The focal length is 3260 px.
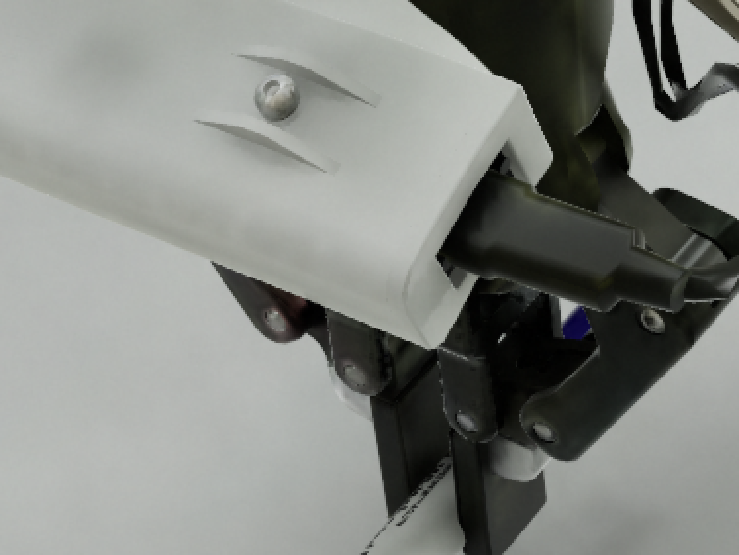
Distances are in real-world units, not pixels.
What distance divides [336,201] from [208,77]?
3.3cm

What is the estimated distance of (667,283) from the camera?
461 millimetres

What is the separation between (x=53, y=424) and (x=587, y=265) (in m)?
0.31

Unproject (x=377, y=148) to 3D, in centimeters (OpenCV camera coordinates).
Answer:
(0.1, -1.9, 47.2)

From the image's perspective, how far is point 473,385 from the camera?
61.7 cm

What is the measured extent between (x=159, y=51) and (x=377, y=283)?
0.06 meters

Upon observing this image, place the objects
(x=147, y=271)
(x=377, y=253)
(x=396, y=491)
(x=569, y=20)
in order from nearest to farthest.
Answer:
(x=377, y=253) → (x=569, y=20) → (x=396, y=491) → (x=147, y=271)

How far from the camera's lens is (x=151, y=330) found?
0.77 metres

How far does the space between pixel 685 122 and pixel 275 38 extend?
33.8 cm

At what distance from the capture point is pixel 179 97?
48.8cm

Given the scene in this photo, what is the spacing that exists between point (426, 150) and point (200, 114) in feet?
0.12

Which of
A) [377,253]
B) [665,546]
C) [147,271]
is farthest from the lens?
[147,271]

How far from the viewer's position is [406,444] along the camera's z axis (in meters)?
0.65

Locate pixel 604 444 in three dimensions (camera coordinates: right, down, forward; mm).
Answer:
(53, 37, 733)

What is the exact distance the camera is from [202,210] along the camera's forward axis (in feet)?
1.57

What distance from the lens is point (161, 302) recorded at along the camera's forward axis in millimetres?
779

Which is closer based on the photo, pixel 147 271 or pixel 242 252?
pixel 242 252

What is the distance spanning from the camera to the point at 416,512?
0.65m

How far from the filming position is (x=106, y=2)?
50.1 cm

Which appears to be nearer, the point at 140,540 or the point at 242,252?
the point at 242,252

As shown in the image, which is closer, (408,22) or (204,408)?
(408,22)

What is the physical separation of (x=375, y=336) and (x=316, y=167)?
0.519 ft

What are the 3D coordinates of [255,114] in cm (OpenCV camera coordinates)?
(-1.7, -2.4, 48.2)
